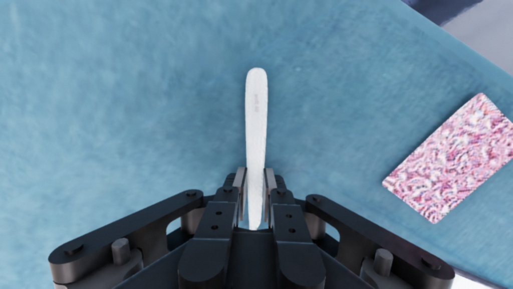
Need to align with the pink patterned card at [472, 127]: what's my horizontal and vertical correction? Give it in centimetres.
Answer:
right 15.3 centimeters / up 4.0 centimeters
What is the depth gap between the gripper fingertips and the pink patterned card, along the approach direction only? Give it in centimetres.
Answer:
0.6 centimeters
